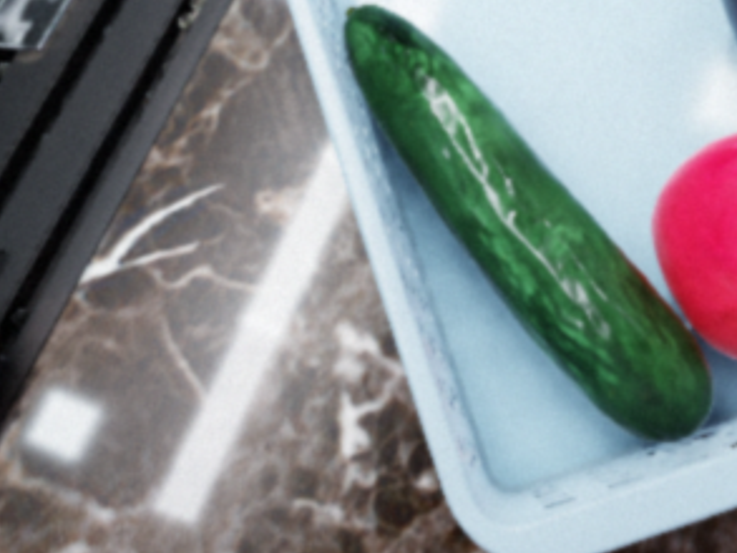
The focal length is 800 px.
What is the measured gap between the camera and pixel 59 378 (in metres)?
0.284

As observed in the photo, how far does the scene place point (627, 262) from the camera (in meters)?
0.229

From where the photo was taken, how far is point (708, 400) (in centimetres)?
21.7

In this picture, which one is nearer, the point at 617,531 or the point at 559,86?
the point at 617,531

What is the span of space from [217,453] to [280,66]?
0.141m

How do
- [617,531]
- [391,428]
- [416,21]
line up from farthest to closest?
[416,21] > [391,428] > [617,531]

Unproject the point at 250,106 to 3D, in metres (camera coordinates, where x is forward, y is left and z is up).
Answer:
(0.300, 0.043, 0.063)

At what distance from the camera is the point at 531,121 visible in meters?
0.277

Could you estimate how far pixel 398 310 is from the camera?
184mm

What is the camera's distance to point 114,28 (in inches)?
12.48

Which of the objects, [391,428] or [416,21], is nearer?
[391,428]

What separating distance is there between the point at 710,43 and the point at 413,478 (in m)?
0.183

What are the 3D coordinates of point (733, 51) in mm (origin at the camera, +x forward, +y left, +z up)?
(272, -130, 80)

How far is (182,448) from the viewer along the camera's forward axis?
10.67 inches

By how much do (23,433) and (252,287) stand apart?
0.292ft

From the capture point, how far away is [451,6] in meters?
0.294

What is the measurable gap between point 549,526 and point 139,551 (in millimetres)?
151
